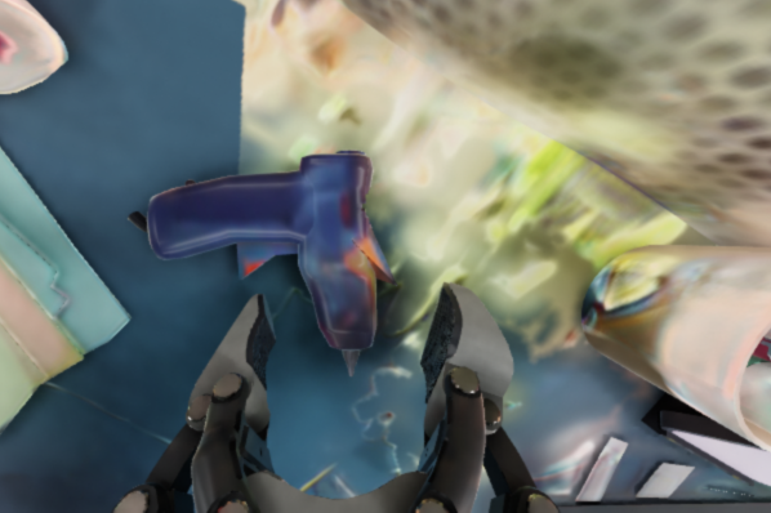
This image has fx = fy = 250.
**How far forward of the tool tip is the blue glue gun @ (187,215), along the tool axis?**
0.5 in.

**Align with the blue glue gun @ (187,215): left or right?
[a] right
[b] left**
b

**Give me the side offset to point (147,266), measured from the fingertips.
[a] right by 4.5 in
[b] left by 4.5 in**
b

